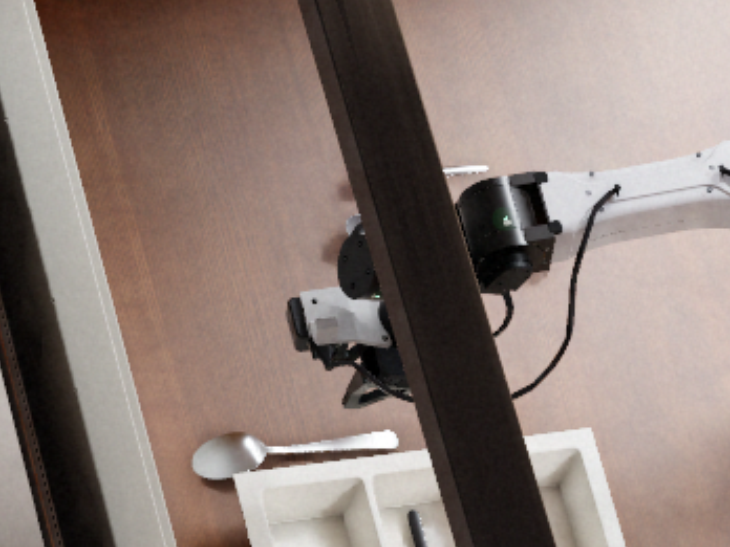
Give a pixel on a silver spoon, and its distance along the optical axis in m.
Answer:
(212, 455), 4.583 m

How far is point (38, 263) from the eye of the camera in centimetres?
420.8

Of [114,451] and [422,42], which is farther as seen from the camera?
[422,42]

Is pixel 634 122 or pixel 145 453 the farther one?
pixel 634 122

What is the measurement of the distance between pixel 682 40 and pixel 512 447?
1.845 m

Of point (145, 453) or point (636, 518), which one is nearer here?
point (145, 453)

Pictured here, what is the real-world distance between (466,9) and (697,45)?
22.2cm

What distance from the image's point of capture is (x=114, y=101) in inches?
187.51

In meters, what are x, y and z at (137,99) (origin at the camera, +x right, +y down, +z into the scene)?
(-0.208, -0.159, 4.769)

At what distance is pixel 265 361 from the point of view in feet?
15.277

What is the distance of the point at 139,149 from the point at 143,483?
26.65 inches

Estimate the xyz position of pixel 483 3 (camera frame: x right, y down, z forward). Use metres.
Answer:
(0.111, -0.254, 4.897)

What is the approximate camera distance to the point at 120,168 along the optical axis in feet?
15.512

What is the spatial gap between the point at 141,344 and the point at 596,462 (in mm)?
417

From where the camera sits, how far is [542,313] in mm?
4738

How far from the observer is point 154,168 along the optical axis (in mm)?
4735

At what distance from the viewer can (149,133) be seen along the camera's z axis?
4.753m

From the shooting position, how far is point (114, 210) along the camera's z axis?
185.22 inches
